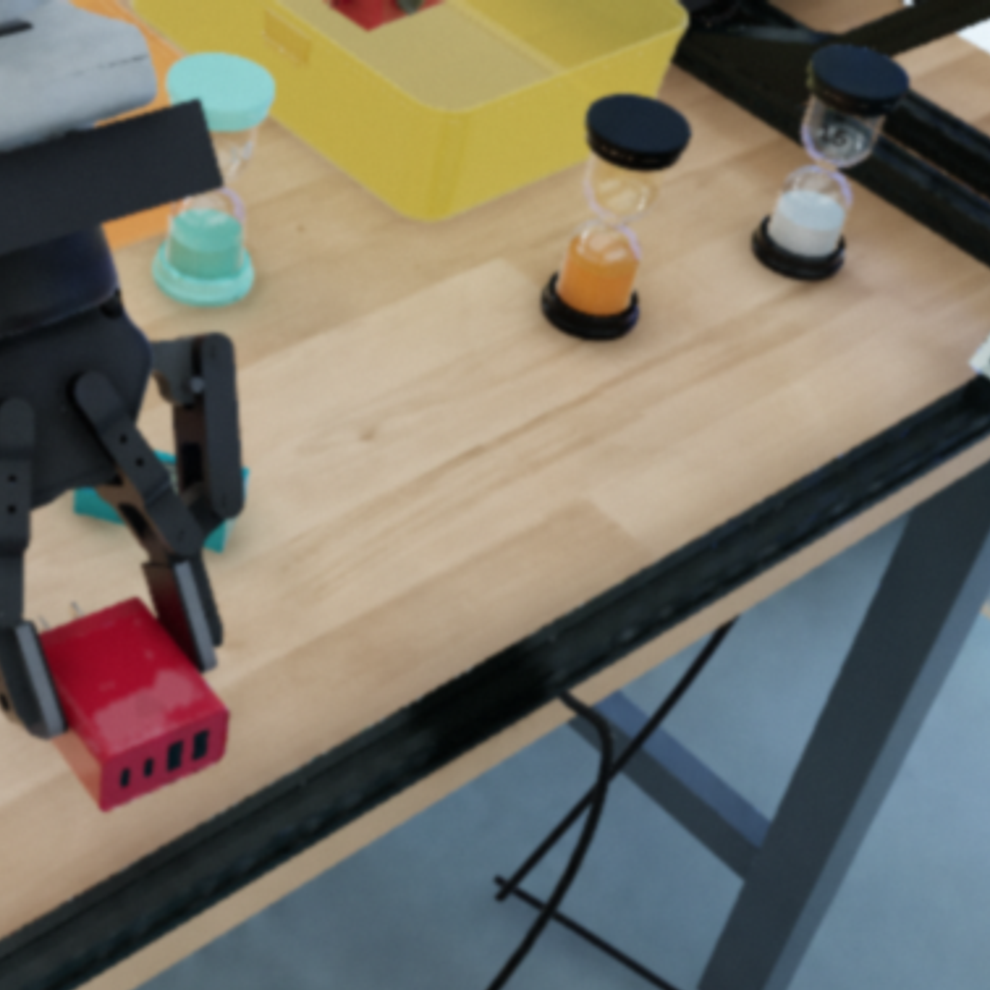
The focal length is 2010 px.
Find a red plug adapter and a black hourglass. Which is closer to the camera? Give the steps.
Red plug adapter: pixel (113, 716), depth ~ 62.5 cm
Black hourglass: pixel (635, 145), depth ~ 85.0 cm
Comparison: 62.5 < 85.0
Closer: red plug adapter
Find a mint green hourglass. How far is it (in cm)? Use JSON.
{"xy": [210, 271], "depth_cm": 89.6}
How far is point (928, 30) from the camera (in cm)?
97.1
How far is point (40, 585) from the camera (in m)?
0.773
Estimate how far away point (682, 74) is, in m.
1.097
